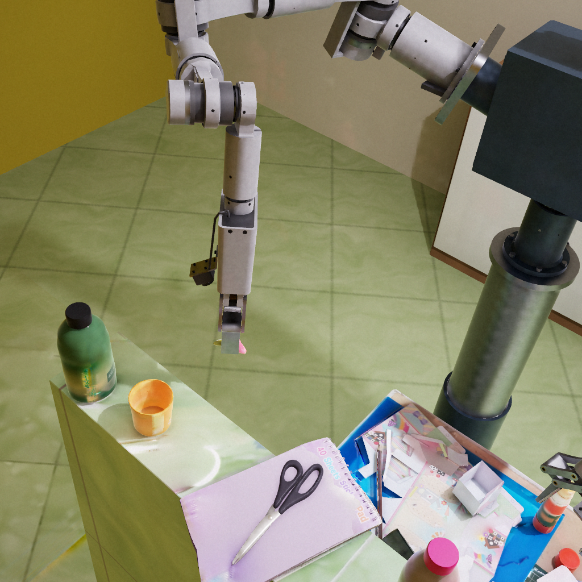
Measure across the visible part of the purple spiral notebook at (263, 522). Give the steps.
Physical size ≈ 21.2 cm
Opposite edges: (196, 552), (355, 482)
Apparent size = √((355 - 196)² + (552 - 482)²) = 174 px
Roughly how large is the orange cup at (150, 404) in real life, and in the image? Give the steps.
Physical size ≈ 7.4 cm
Opposite edges: (150, 379), (150, 436)
Apparent size = 436 - 379 = 57 px
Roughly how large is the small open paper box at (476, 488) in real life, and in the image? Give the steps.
Physical size ≈ 7.0 cm
Opposite edges: (461, 502), (495, 473)
Apparent size = √((495 - 461)² + (502 - 473)²) = 45 px
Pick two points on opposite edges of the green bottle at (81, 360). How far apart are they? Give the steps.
Physical size ≈ 6.5 cm
Opposite edges: (61, 364), (112, 354)
Apparent size = √((112 - 61)² + (364 - 354)²) = 52 px
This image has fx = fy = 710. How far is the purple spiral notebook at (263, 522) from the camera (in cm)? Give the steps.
Depth = focal length × physical size / apparent size = 710 × 21.2 / 174 = 86.5 cm
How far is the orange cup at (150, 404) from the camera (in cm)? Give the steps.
Depth = focal length × physical size / apparent size = 710 × 7.4 / 57 = 92.2 cm
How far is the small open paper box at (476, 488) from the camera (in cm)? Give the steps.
Depth = focal length × physical size / apparent size = 710 × 7.0 / 45 = 110.4 cm
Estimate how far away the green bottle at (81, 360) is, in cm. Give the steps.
Depth = focal length × physical size / apparent size = 710 × 6.5 / 52 = 88.8 cm
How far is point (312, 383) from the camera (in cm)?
260.5
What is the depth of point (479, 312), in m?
1.399
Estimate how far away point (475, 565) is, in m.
1.054
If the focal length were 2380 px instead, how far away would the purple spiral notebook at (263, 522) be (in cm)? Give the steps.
Depth = focal length × physical size / apparent size = 2380 × 21.2 / 174 = 290.0 cm
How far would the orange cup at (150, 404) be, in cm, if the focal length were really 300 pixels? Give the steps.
Depth = focal length × physical size / apparent size = 300 × 7.4 / 57 = 38.9 cm
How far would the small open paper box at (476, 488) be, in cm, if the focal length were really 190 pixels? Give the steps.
Depth = focal length × physical size / apparent size = 190 × 7.0 / 45 = 29.6 cm
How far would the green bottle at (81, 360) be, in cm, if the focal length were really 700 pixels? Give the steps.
Depth = focal length × physical size / apparent size = 700 × 6.5 / 52 = 87.5 cm
